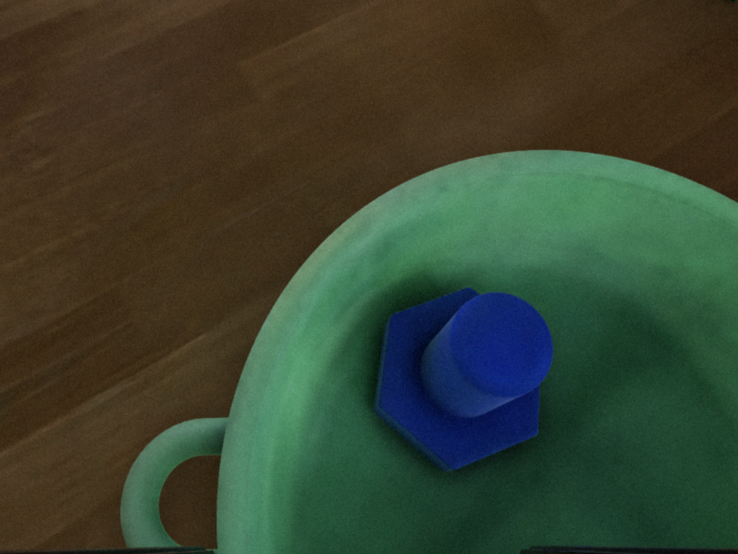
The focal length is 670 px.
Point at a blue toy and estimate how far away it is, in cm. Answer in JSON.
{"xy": [446, 408], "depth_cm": 17.2}
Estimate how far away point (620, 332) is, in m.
0.203
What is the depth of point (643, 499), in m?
0.183
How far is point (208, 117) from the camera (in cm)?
23.4
